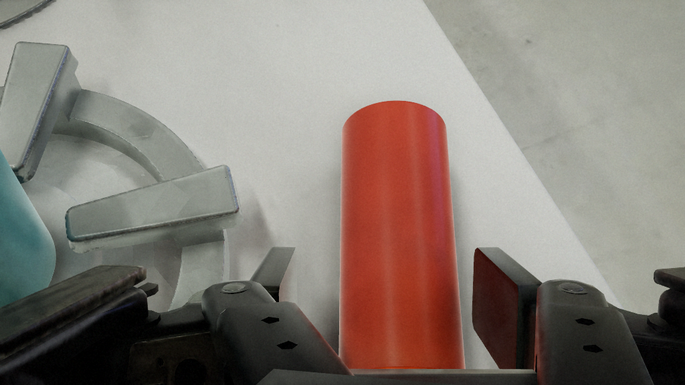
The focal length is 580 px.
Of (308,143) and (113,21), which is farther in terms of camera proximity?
(113,21)

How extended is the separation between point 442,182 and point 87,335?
0.111 m

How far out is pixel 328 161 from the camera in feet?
0.685

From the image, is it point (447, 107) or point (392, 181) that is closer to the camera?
point (392, 181)

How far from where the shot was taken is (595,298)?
0.334 ft

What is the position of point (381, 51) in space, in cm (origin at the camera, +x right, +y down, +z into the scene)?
(1.6, -5.7, 23.7)

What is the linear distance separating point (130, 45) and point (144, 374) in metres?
0.163

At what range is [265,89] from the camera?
22.2 cm

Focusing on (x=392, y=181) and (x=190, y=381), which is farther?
(x=392, y=181)

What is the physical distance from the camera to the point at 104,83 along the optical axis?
0.710 feet

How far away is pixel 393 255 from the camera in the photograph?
0.510ft

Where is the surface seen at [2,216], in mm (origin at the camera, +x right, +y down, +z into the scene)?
(-75, 5, 129)

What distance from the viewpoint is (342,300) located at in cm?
16.1

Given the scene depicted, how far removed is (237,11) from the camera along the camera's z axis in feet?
0.788

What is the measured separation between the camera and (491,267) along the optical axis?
136 millimetres

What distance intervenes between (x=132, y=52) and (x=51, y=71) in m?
0.045

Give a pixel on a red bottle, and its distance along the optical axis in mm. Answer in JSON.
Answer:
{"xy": [416, 277], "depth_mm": 152}

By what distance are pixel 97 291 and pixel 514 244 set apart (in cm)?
14.5
